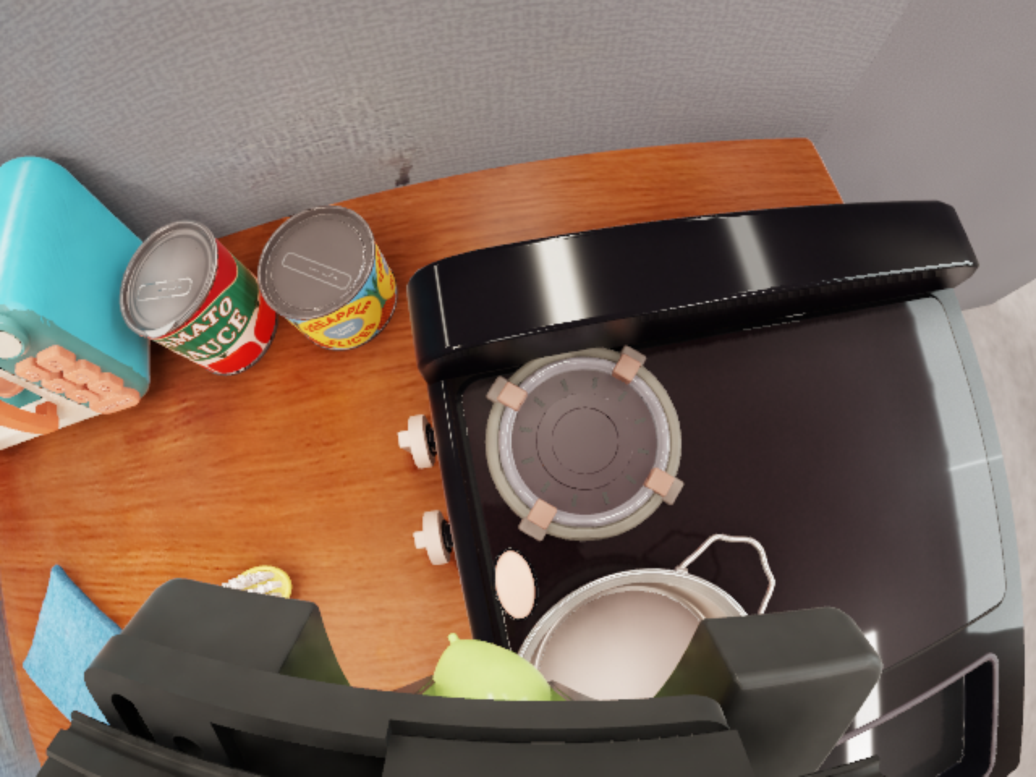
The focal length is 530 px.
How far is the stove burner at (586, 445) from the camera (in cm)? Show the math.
Actual size ≈ 8.7 cm
Endpoints: (487, 464), (679, 428)
Apparent size = √((679 − 487)² + (464 − 428)²) = 195 px
Distance from the camera = focal length × actual size ÷ apparent size = 530 × 8.7 ÷ 195 = 23.6 cm
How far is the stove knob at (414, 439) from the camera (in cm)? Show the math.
Actual size ≈ 2.6 cm
Endpoints: (410, 416), (420, 467)
Apparent size = √((420 − 410)² + (467 − 416)²) = 52 px
Distance from the camera = focal length × actual size ÷ apparent size = 530 × 2.6 ÷ 52 = 26.5 cm
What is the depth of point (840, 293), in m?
0.227
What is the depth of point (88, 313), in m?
0.221
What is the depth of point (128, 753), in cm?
3.1
